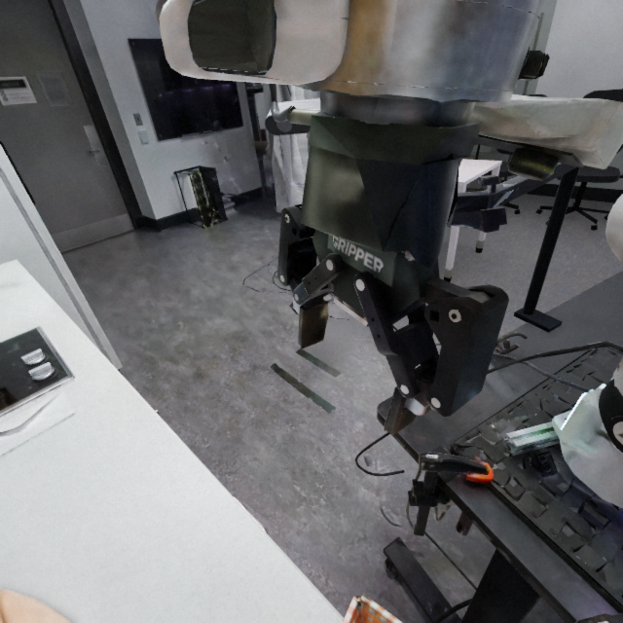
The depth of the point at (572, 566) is 42 cm.
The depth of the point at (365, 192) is 13 cm.
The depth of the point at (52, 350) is 81 cm.
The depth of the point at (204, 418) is 173 cm.
